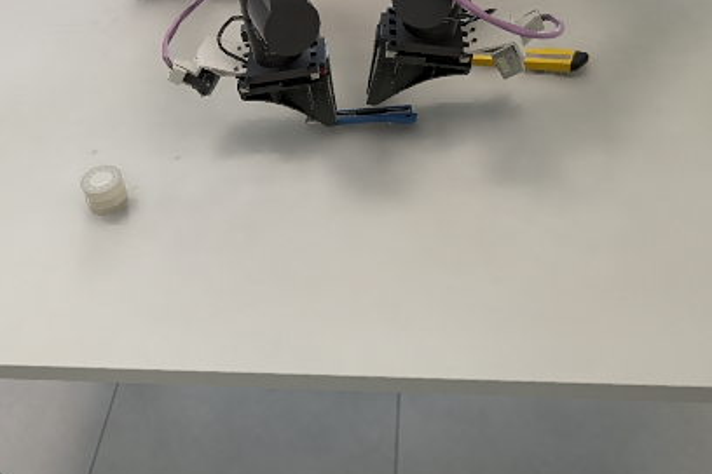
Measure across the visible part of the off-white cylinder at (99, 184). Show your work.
Actual span ~ 4.7 cm
Edges: (83, 192), (121, 174)
Span in pixels = sqrt((121 - 83)**2 + (192 - 174)**2) = 42 px
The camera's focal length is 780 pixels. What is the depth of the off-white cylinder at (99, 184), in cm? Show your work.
Depth = focal length * actual span / span in pixels = 780 * 4.7 / 42 = 87.3 cm
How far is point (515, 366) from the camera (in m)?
0.688
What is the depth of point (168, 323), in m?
0.781
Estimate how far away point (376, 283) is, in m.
0.774
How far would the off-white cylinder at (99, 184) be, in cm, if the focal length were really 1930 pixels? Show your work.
Depth = focal length * actual span / span in pixels = 1930 * 4.7 / 42 = 216.0 cm
